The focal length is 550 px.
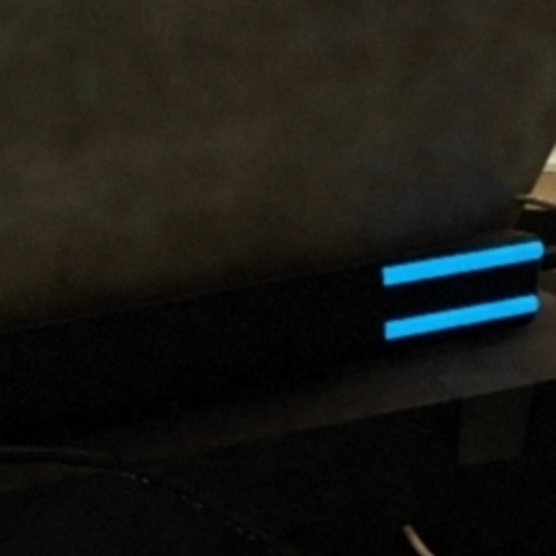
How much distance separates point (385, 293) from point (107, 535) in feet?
0.474

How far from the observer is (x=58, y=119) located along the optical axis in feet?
0.570

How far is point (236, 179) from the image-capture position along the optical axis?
0.674 feet

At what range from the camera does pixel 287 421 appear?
0.635 ft

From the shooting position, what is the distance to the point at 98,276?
0.714 ft

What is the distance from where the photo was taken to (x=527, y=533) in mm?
215

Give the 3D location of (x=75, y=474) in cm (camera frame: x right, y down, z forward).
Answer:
(-7.0, 6.9, 17.5)

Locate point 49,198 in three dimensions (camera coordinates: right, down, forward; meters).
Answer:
(-0.076, -0.022, 0.190)

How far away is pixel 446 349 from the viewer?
0.242 m

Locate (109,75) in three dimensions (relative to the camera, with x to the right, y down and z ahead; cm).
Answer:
(-4.8, -5.3, 17.0)

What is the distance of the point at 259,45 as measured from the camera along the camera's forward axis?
0.581 ft

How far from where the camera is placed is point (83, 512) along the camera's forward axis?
177 millimetres

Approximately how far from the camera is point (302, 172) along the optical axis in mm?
212

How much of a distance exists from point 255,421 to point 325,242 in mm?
83
